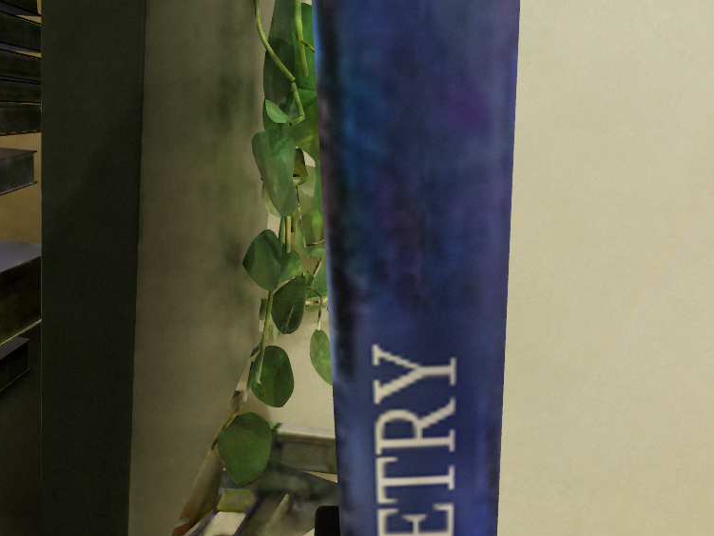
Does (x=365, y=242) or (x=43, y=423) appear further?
(x=43, y=423)

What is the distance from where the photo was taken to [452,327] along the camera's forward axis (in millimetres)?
89

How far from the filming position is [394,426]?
0.310 feet

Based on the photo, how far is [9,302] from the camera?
1.240 feet

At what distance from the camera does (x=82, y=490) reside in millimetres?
243

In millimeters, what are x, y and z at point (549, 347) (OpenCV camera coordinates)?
(221, 91, 665)

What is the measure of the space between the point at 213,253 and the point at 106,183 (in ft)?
0.478

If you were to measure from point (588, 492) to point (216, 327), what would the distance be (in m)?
0.547

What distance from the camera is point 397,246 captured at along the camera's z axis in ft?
0.277

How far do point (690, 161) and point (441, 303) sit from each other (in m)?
0.641

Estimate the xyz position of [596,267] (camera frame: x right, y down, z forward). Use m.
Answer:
(0.268, -0.002, 0.642)

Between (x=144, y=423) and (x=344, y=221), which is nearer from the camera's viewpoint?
(x=344, y=221)

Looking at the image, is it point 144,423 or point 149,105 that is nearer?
point 149,105

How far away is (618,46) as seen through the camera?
58.5cm

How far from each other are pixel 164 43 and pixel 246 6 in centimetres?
17.2

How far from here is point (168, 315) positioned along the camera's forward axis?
272mm

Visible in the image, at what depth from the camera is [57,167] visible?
0.690 feet
